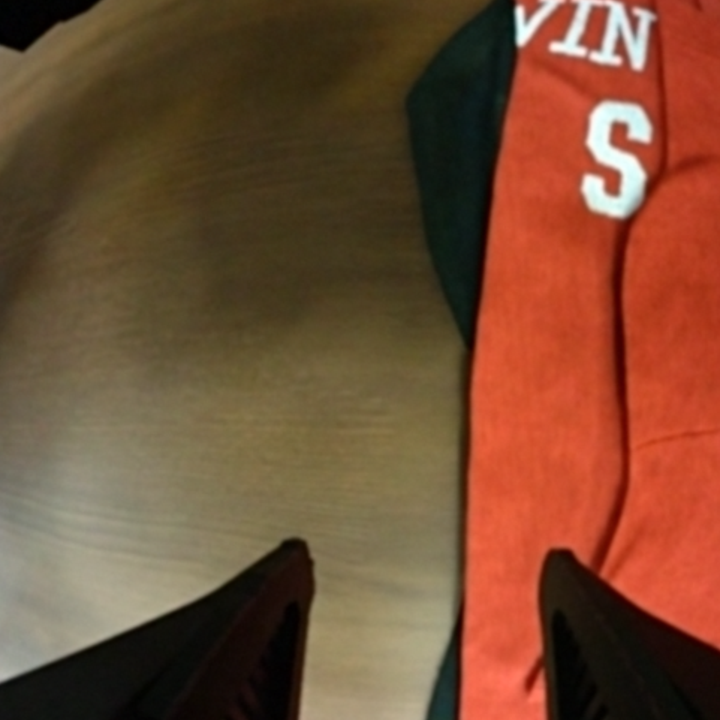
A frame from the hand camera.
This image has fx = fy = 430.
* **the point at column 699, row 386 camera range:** 118 millimeters
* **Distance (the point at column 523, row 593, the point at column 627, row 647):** 114 millimeters
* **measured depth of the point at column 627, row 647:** 36 millimeters
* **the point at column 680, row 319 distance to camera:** 119 millimeters
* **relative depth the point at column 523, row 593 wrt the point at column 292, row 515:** -31 millimeters
